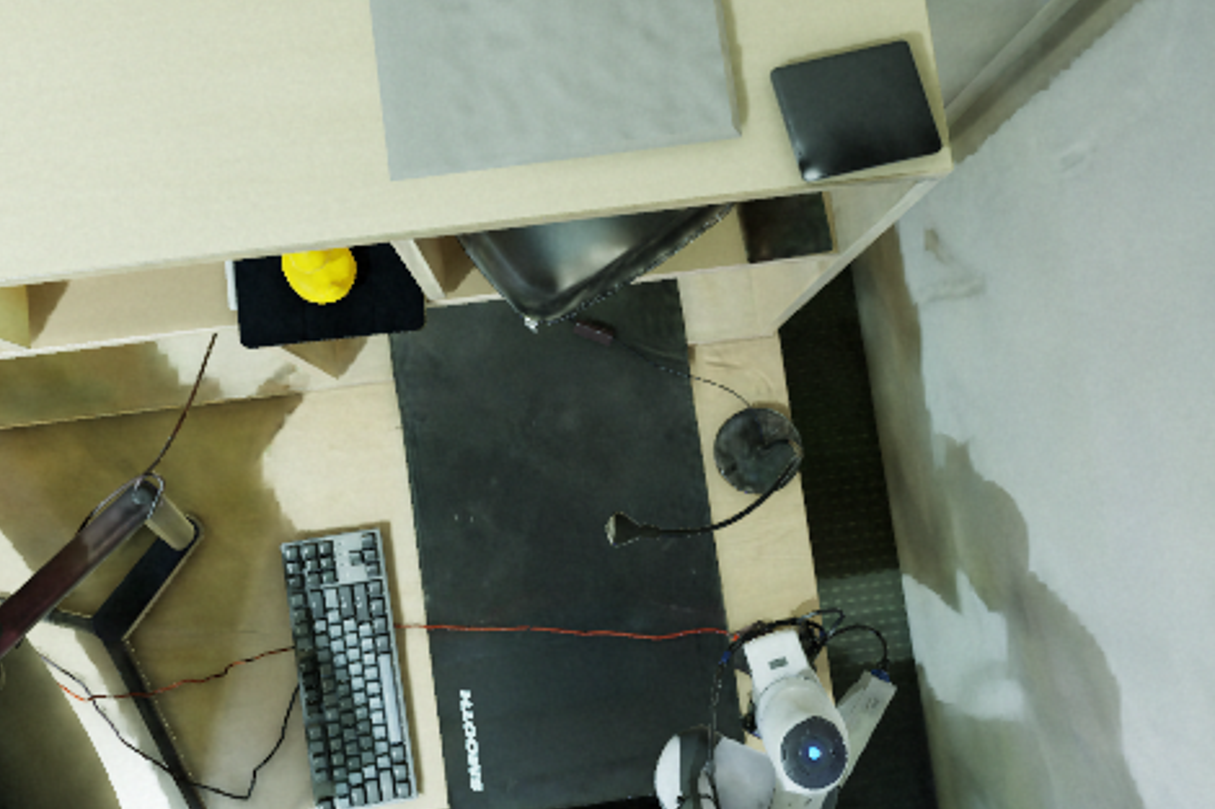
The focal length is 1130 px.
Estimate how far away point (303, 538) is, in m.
1.54
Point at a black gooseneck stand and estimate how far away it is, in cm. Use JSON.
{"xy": [774, 471], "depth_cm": 153.4}
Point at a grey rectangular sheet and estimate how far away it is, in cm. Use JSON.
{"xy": [538, 47], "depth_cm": 81.6}
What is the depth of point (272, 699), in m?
1.51
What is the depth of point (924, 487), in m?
2.08
